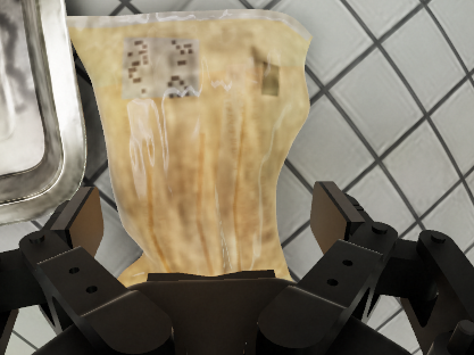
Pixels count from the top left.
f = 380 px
Please say if point (471, 141) is on the left or right of the tool.
A) left B) right
Answer: B)
do i go right to grab point (46, 158)?
A) No B) Yes
Answer: A)
how far is point (46, 158) in front of gripper along the direction its pointing
A) 4.5 cm B) 2.6 cm
Answer: B)
What is the projected distance from the fingertips to point (471, 141) along the approach direction?
A) 3.6 cm B) 5.8 cm
Answer: A)
